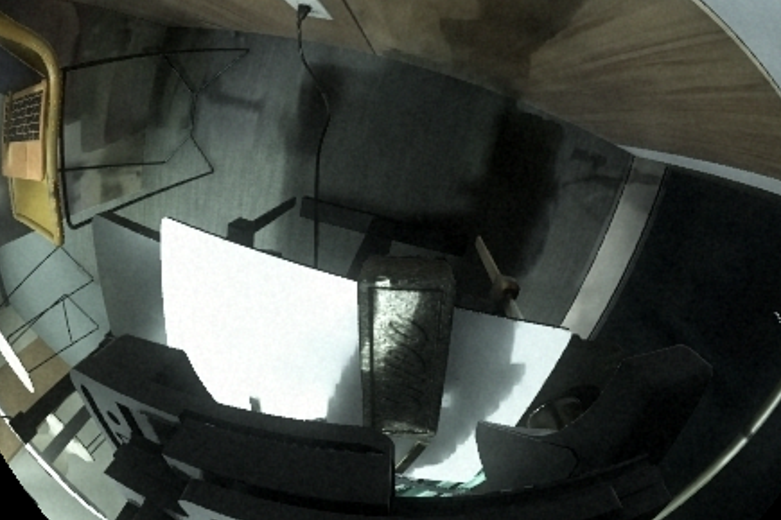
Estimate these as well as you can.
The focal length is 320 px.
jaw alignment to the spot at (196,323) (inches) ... left 6 and up 0
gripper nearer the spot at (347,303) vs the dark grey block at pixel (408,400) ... dark grey block at pixel (408,400)
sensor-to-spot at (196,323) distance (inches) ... 8
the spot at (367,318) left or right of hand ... left
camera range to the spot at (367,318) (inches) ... 6
